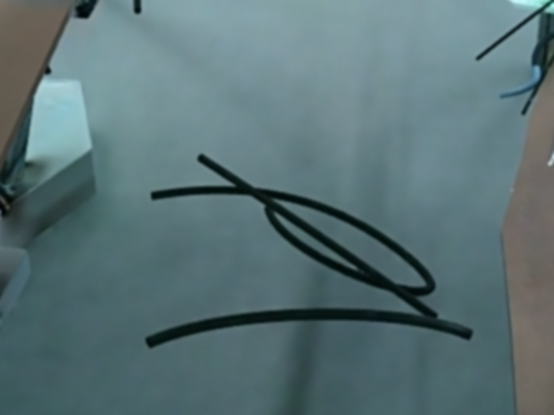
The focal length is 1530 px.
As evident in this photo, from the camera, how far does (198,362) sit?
286.8 centimetres

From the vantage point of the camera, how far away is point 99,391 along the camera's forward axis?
281.2 cm

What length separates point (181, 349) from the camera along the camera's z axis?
2897 mm

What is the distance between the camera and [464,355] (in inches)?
112.89

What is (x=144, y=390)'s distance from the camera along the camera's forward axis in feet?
9.225

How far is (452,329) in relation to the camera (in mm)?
1567

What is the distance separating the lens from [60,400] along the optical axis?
2797mm

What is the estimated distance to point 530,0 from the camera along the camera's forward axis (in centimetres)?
245.6

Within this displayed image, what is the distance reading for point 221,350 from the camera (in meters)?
2.891
